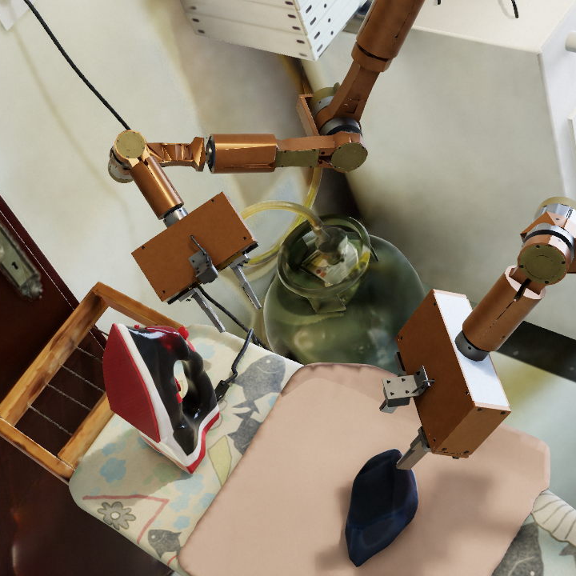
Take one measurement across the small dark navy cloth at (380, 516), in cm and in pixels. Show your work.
Actual span ≈ 13.1 cm
Endpoints: (374, 555), (393, 448)
Span in the image = √((393 - 374)² + (555 - 448)²) = 109 px
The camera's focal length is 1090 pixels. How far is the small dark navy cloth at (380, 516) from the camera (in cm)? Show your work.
Depth = focal length × actual span / span in the image = 1090 × 13.1 / 109 = 131.0 cm
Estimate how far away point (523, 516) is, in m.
1.274
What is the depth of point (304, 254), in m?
2.220
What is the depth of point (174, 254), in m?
1.521
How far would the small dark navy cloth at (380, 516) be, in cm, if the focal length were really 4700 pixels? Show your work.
Depth = focal length × actual span / span in the image = 4700 × 13.1 / 109 = 564.9 cm
